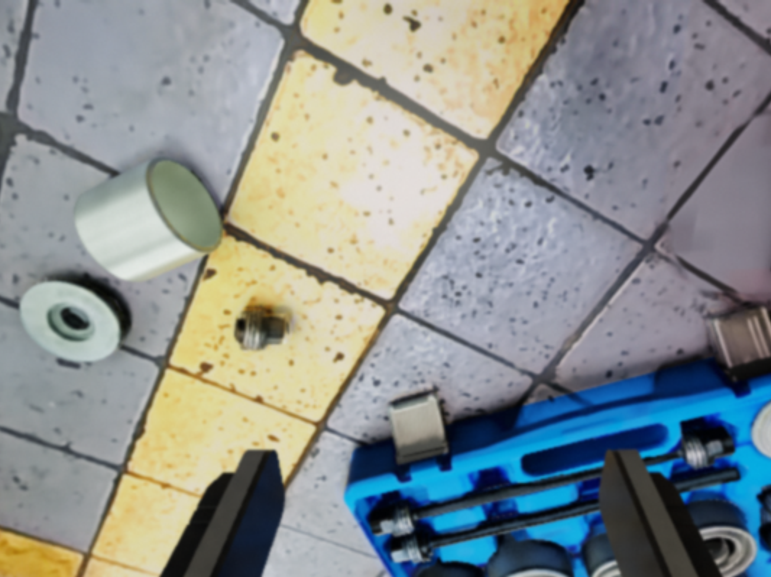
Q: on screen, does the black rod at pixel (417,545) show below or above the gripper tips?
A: In the photo, the black rod at pixel (417,545) is below the gripper tips.
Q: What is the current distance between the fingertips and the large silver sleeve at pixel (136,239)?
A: 11 in, roughly.
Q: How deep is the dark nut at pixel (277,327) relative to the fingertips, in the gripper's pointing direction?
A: Approx. 10 in.
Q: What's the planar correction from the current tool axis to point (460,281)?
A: In the gripper's own frame, pointing the fingers straight at point (460,281) calls for a shift of 1 in to the right and 3 in down.
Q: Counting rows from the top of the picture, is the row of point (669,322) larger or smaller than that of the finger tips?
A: The row number is smaller for point (669,322).
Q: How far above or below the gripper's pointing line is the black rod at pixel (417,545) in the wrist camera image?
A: Moving 13 in down aligns it.
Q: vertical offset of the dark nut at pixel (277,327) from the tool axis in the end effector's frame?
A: In the tool frame, the vertical correction needed to align with the dark nut at pixel (277,327) is 4 in down.
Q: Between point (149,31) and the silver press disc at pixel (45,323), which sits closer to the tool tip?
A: Point (149,31) is nearer.
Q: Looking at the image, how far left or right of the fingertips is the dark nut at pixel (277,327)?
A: 5 in to the left or so.
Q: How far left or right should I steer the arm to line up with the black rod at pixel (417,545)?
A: 1 in to the left, more or less.
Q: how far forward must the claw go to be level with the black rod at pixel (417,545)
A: The black rod at pixel (417,545) is 9 in ahead.
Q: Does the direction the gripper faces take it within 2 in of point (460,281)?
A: no
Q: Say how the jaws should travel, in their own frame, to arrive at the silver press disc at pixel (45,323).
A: The fingertips will meet the silver press disc at pixel (45,323) after a gripper-frame move of 13 in to the left, 4 in down and 10 in forward.
